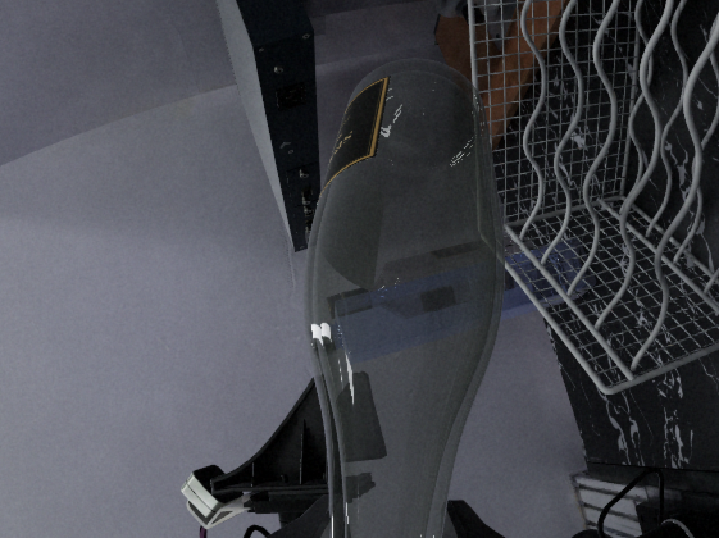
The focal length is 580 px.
Measure the clear empty wine bottle at pixel x=428, y=295 to the point at x=321, y=443, straight line. Use a full sentence.
The straight-line distance between the clear empty wine bottle at pixel x=428, y=295 and the point at x=321, y=443 is 0.255 meters.
Is the separation between the point at x=74, y=523 and the camera under 0.3 meters?
No.
distance camera the clear empty wine bottle at pixel x=428, y=295
Use a full sentence.
The camera sees the clear empty wine bottle at pixel x=428, y=295 at a depth of 0.179 meters.
What's the distance from my viewpoint to the point at x=218, y=218? Use a full sentence.
From the lens, the point at x=218, y=218 is about 0.862 meters away.
What's the depth of the point at x=149, y=469 in this frame? Use a full sentence.
The point at x=149, y=469 is at a depth of 0.770 meters.
The point at x=321, y=443 is how far from the camera? Use a full sentence.
The point at x=321, y=443 appears at a camera distance of 0.401 meters.
distance camera the point at x=265, y=402
Use a full sentence.
From where the picture was taken, the point at x=265, y=402 is about 0.800 meters away.
